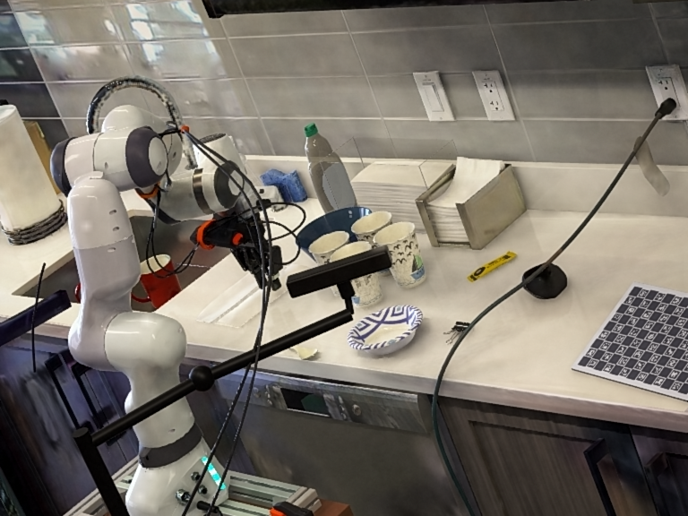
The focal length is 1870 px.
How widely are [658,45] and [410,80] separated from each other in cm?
66.8

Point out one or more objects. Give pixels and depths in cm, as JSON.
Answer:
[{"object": "white napkin", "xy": [239, 296], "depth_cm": 400.1}, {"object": "yellow condiment packet", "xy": [507, 256], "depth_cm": 371.0}, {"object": "napkin holder", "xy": [480, 226], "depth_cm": 378.6}, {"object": "paper towel roll", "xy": [33, 184], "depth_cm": 473.1}]

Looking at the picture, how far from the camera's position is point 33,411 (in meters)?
4.630

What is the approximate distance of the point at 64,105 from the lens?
4893 mm

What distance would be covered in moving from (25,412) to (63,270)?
0.371m

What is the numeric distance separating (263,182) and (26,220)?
0.704 meters

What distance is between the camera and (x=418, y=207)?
385.0 cm

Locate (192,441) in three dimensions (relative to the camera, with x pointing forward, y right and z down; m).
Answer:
(3.426, -0.278, 0.335)

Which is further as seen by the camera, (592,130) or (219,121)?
(219,121)

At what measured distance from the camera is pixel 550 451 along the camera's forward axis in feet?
10.905

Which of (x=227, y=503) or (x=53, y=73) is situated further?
(x=53, y=73)

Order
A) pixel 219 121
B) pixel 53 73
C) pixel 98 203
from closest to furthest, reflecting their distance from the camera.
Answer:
pixel 98 203, pixel 219 121, pixel 53 73

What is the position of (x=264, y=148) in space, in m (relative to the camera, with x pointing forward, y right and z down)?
(4.412, -0.187, -0.259)

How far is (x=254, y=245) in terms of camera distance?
371.6 cm

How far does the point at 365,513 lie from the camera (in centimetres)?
378.5

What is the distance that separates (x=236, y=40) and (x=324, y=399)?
101.1 centimetres

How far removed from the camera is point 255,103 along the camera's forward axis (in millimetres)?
4342

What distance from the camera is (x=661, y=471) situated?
3.102 metres
